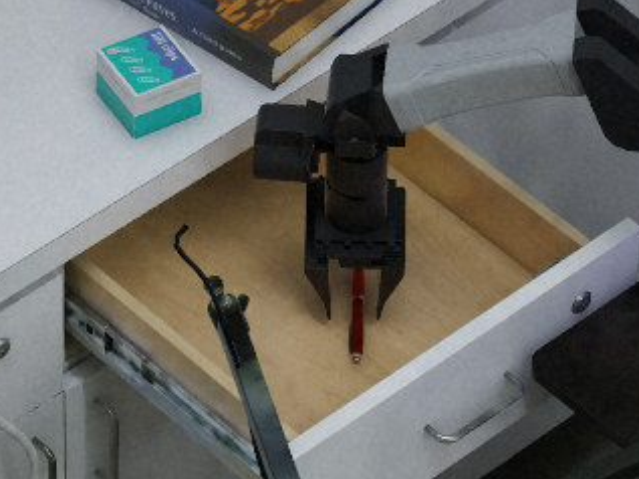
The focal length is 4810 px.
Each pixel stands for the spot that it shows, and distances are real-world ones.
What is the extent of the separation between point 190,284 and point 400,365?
22.0cm

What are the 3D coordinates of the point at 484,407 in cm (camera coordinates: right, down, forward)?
(15.2, 15.5, 443.9)

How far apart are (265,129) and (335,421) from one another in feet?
0.912

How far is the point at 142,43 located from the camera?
4.456 meters

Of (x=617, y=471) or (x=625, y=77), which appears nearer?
(x=617, y=471)

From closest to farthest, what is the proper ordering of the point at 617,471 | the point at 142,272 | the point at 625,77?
the point at 617,471 → the point at 625,77 → the point at 142,272

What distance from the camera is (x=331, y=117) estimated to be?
430.7cm

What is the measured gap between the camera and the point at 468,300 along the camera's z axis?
4531 mm

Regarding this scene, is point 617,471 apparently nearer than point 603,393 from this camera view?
Yes

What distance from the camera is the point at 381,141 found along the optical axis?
14.323 feet

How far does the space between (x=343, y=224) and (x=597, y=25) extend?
324mm

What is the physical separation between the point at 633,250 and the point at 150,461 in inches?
21.48

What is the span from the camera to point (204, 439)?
441.2 centimetres

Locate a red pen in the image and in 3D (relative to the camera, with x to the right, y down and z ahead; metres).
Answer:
(357, 351), at (0.036, 0.104, 4.465)

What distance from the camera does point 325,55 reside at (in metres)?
4.532

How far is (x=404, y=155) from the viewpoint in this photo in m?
4.628

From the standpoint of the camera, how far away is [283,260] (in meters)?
4.562

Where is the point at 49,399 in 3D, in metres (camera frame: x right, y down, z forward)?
(-0.253, 0.150, 4.498)
